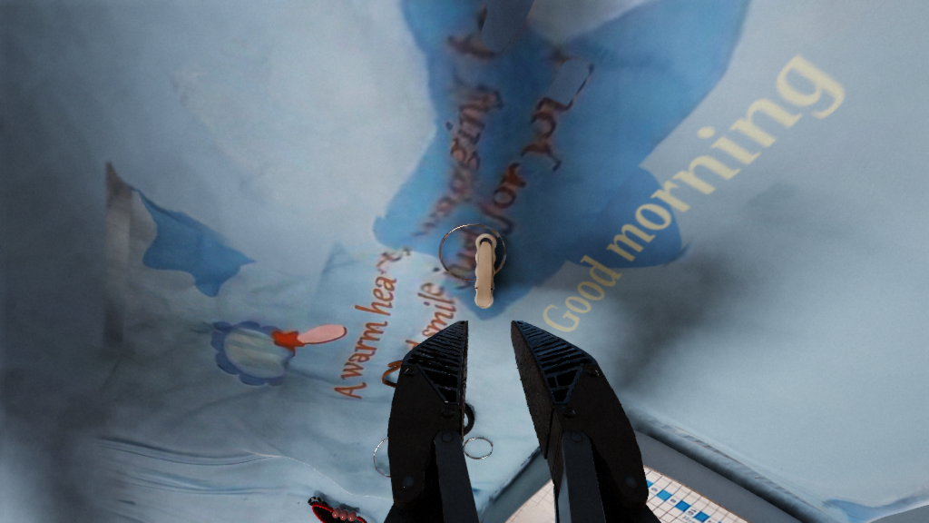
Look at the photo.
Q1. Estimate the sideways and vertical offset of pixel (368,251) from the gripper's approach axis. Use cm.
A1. Go 8.0 cm to the left and 3.1 cm up.

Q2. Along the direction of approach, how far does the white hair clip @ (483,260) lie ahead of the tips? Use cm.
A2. It's 3.6 cm.

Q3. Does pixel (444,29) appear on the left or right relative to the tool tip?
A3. Pixel (444,29)? left.

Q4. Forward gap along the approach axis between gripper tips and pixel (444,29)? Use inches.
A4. Pixel (444,29): 0.9 in.

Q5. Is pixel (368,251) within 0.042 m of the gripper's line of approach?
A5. no

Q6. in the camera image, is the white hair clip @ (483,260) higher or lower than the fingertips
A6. The white hair clip @ (483,260) is higher in the camera image.

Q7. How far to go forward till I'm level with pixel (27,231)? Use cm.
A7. Something like 4.6 cm.

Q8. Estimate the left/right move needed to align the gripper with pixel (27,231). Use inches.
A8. Approximately 12.3 in to the left.

